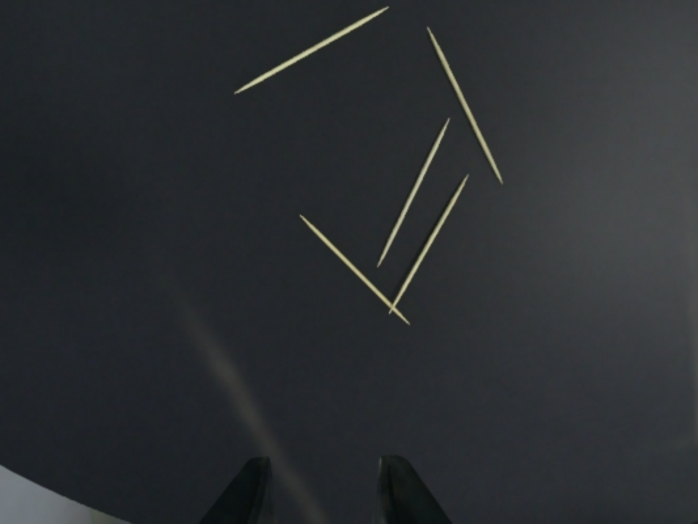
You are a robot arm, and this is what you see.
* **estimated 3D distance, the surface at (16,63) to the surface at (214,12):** 7.5 cm.
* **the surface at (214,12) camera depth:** 20.0 cm.
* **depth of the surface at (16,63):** 20.7 cm.
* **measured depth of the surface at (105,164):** 21.7 cm.
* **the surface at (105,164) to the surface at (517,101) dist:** 15.4 cm.
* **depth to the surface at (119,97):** 20.9 cm.
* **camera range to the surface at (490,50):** 20.1 cm.
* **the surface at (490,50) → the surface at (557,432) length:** 15.7 cm.
